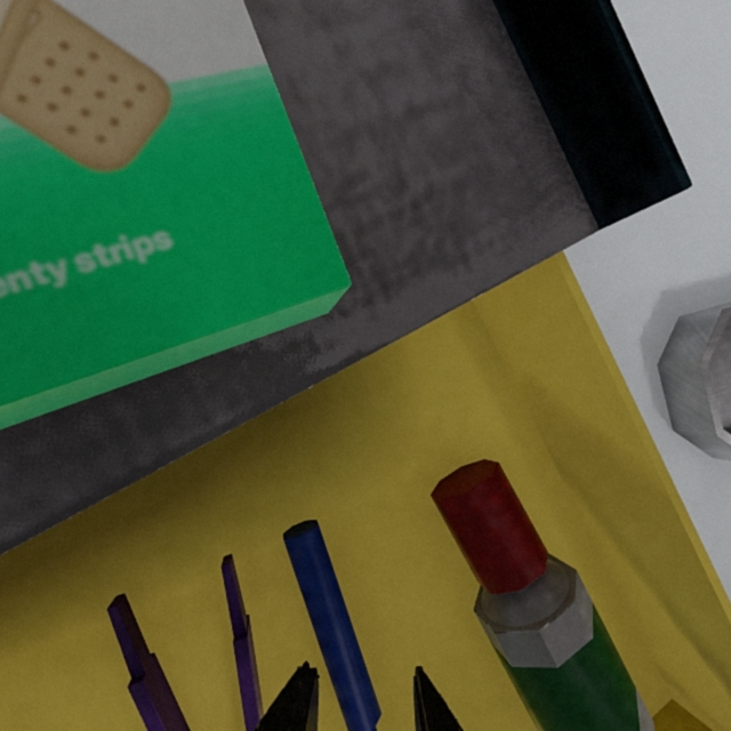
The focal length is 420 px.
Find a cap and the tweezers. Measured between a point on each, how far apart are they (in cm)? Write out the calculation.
Cap: at (508, 528), depth: about 12.0 cm
Tweezers: at (138, 661), depth: about 11.1 cm
Offset across the image: about 10.6 cm
Depth offset = 12.0 - 11.1 = 0.9 cm
Total distance = sqrt(offset across the image^2 + depth offset^2) = sqrt(10.6^2 + 0.9^2) = 10.6 cm
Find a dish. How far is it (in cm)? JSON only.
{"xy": [727, 361], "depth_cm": 17.9}
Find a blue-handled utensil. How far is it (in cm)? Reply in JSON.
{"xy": [303, 555], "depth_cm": 12.1}
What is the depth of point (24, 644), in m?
0.114
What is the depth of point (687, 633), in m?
0.134
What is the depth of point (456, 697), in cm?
14.3
